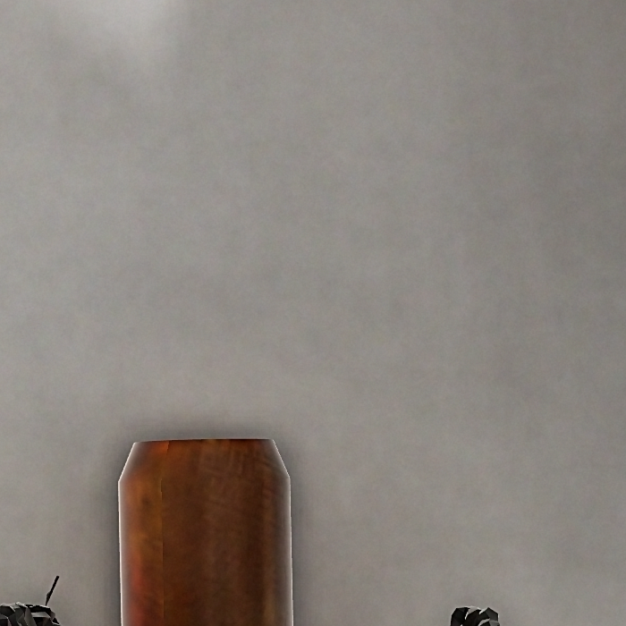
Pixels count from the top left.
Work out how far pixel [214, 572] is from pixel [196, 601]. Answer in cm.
0.3 centimeters
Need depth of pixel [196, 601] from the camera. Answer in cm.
10.7 centimeters
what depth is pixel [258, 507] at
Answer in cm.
11.1 centimeters
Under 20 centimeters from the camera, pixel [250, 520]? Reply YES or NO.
YES
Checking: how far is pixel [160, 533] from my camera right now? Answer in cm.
10.9 centimeters
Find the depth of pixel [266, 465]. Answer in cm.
11.3 centimeters
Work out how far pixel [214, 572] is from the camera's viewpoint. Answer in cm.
10.8 centimeters
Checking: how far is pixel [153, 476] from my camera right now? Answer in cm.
11.0 centimeters
